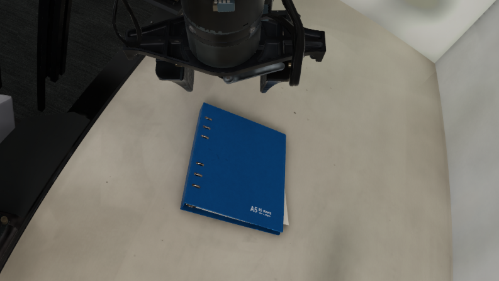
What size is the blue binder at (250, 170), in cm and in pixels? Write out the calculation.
Real size ≈ 15.5 cm
Edges: (190, 155), (285, 180)
Size in the image = √((285 − 190)² + (180 − 155)²) = 98 px
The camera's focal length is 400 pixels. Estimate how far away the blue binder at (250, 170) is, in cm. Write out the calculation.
Depth = focal length × real size / size in the image = 400 × 15.5 / 98 = 63.3 cm
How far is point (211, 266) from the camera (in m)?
0.526
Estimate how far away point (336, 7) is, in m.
1.039
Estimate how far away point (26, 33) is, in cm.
148.4
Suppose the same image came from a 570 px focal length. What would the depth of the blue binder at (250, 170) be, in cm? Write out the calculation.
Depth = focal length × real size / size in the image = 570 × 15.5 / 98 = 90.2 cm
